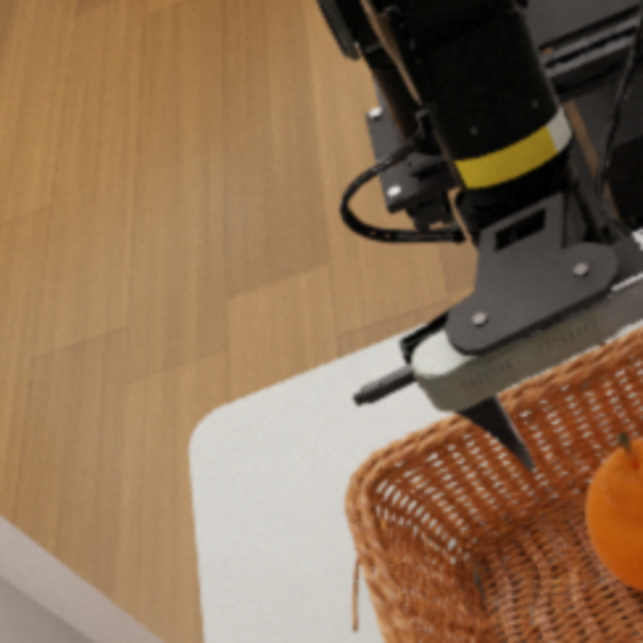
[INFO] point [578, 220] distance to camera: 526 millimetres
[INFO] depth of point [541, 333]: 473 millimetres
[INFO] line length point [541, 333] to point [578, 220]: 77 millimetres
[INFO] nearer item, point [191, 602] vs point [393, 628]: point [393, 628]
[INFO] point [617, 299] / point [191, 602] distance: 1354 millimetres
